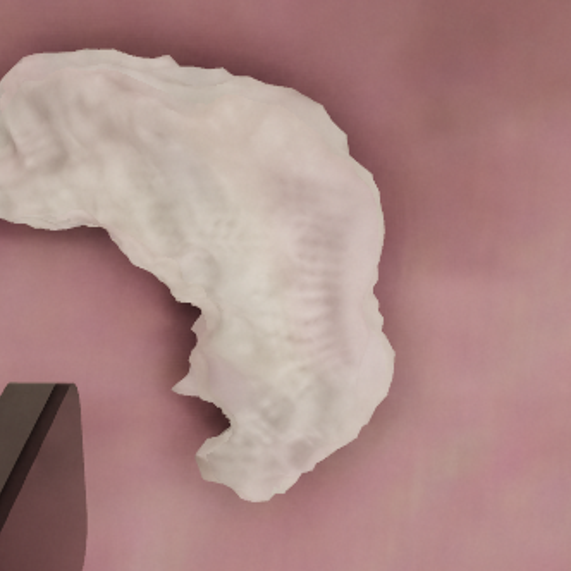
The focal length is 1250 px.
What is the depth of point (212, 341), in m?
0.16
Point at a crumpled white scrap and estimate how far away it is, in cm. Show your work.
Pixel: (277, 186)
Edge pixels: (19, 60), (379, 403)
Size in the image = √((379 − 19)² + (403 − 60)²) = 497 px
Physical size ≈ 6.1 cm
Distance = focal length × physical size / size in the image = 1250 × 6.1 / 497 = 15.3 cm
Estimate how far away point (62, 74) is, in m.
0.14
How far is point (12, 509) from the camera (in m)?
0.10
